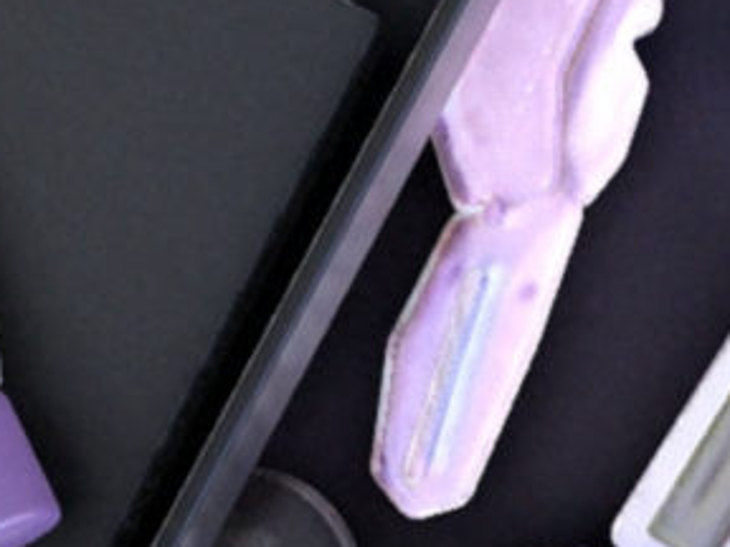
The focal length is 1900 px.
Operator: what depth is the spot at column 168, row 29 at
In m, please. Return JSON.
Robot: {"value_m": 0.287}
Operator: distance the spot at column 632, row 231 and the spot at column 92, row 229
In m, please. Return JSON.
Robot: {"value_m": 0.093}
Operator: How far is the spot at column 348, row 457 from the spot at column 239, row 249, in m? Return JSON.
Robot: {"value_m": 0.057}
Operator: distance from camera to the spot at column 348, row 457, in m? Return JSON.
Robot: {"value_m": 0.328}
